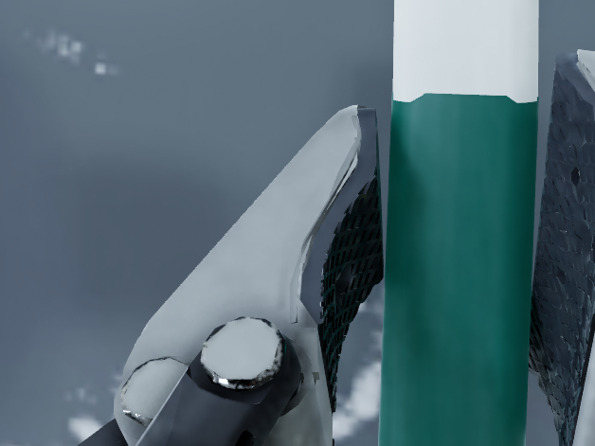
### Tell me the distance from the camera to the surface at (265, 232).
around 11.0 cm

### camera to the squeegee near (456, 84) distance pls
around 12.0 cm

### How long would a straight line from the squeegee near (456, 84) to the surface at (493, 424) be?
around 4.6 cm

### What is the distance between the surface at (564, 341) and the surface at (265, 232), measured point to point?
around 4.2 cm

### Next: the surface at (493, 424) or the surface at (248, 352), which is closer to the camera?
the surface at (248, 352)

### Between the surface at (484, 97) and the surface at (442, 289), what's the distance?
around 2.6 cm

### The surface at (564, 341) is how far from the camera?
around 11.9 cm

